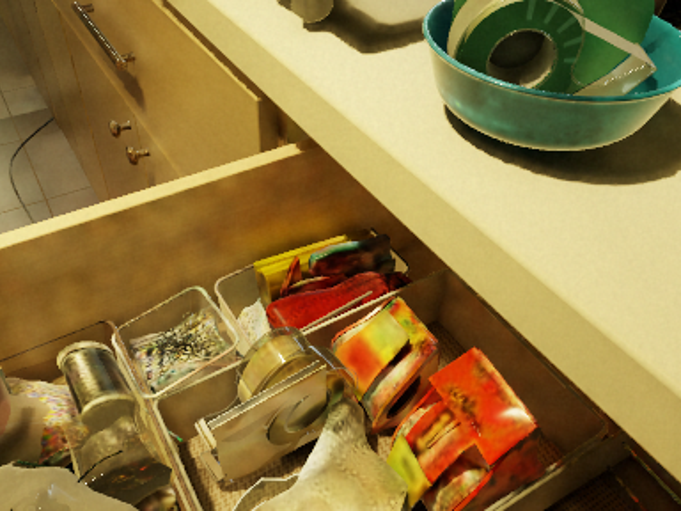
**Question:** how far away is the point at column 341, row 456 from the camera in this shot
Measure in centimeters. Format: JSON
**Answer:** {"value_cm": 34.7}

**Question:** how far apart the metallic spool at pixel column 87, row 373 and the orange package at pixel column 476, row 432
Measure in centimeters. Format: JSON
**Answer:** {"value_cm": 23.0}

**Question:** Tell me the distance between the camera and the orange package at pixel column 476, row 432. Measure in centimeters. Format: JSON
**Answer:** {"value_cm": 30.4}

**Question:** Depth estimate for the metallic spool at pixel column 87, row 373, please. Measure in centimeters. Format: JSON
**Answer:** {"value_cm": 36.1}

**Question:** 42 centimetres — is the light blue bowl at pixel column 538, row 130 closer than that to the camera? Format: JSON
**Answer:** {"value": true}

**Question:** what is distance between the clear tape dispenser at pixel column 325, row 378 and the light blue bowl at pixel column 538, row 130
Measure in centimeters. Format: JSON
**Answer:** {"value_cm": 17.9}

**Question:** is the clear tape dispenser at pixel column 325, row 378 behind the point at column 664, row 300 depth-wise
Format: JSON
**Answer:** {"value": true}

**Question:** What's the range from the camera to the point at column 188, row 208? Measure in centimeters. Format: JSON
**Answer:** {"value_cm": 37.9}

